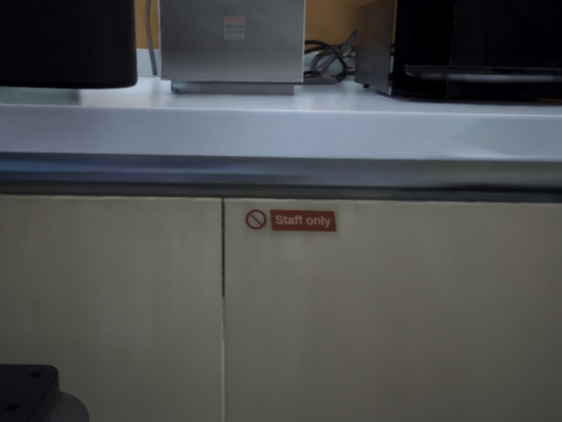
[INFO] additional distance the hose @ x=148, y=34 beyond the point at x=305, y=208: 478 millimeters.
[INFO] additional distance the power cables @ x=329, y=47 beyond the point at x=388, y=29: 270 millimeters.
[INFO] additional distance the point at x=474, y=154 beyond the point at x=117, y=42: 476 millimeters.
